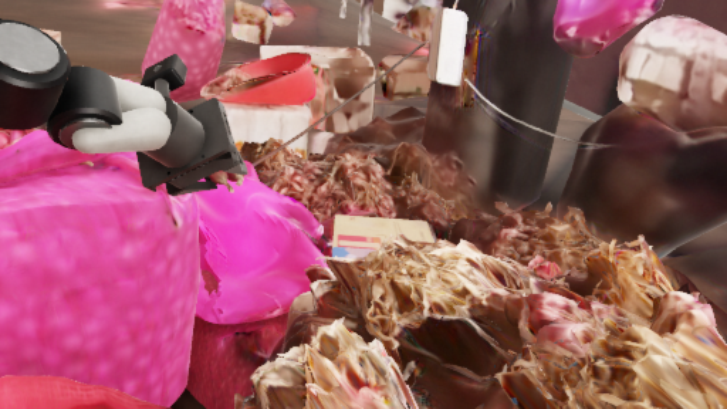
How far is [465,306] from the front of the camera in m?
0.445

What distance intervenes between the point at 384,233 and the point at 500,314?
0.741 metres

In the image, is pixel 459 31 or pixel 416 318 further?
pixel 459 31

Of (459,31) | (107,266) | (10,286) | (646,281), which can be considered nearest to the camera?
(646,281)

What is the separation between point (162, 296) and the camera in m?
0.700

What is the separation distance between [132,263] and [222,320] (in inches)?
9.17

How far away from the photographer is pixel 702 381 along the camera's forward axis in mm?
294

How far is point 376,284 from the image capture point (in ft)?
1.495

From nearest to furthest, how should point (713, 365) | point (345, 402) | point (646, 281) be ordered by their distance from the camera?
point (345, 402)
point (713, 365)
point (646, 281)

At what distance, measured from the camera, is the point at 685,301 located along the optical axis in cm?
41.8

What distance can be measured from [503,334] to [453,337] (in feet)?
0.133

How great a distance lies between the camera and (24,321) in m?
0.597

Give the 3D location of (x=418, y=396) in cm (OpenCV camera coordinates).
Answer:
(4.2, 14.8, 39.7)

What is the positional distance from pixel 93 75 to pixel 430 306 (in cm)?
34.3

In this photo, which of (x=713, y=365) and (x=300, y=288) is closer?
(x=713, y=365)

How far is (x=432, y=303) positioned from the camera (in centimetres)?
44.1

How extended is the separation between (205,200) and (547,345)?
804 millimetres

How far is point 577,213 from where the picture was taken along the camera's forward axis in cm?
111.4

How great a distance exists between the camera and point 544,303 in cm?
42.1

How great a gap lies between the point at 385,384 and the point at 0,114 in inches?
13.38

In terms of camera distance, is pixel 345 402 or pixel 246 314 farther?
pixel 246 314

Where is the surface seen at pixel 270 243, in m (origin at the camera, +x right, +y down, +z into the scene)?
(-0.183, 0.077, 1.020)

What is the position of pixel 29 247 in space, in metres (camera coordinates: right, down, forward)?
(-0.365, 0.047, 0.564)
